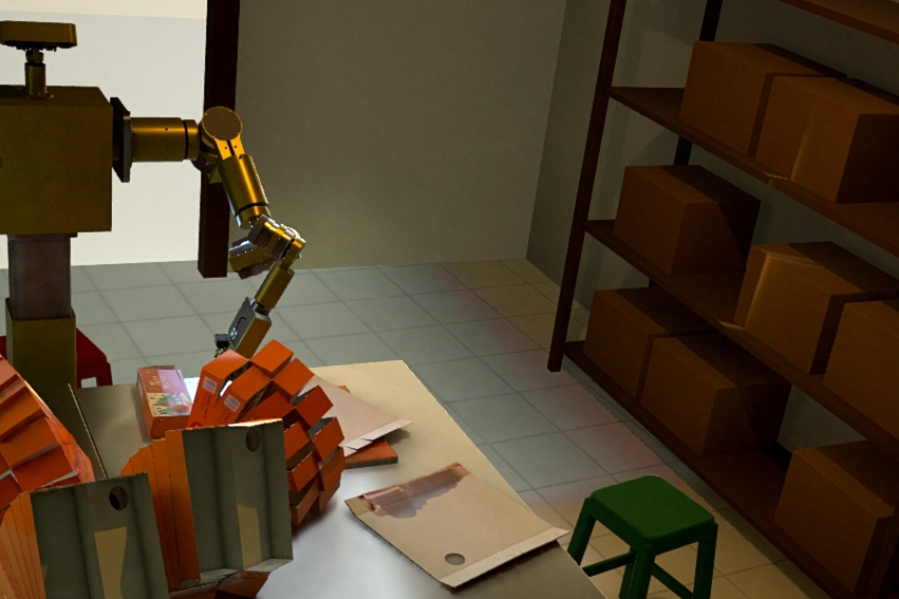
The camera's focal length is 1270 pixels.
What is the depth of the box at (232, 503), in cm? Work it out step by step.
True span ≈ 24.8 cm
Opposite edges: (223, 424), (240, 571)
Apparent span = sqrt((240 - 223)^2 + (571 - 424)^2) = 148 px
Distance from the camera = focal length * true span / apparent span = 1270 * 24.8 / 148 = 212.8 cm
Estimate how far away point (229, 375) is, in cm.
235.5
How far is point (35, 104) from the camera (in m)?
2.724
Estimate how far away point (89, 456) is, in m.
2.606
